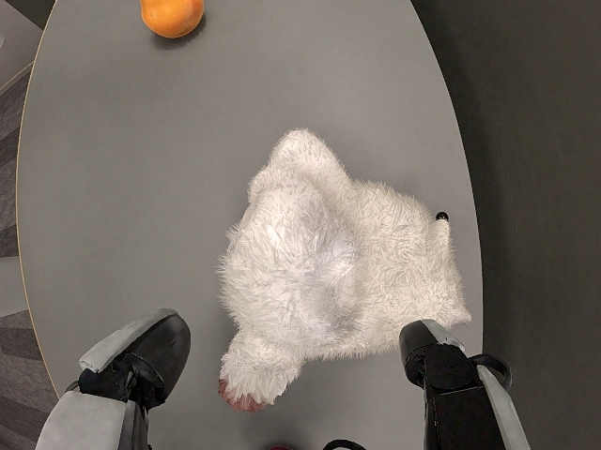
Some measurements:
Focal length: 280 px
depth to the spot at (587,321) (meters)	0.22
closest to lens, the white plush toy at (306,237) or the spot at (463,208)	white plush toy at (306,237)
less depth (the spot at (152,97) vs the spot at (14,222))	spot at (152,97)
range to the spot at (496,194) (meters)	0.42
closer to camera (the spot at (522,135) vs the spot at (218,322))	spot at (218,322)
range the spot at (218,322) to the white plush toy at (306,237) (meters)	0.19
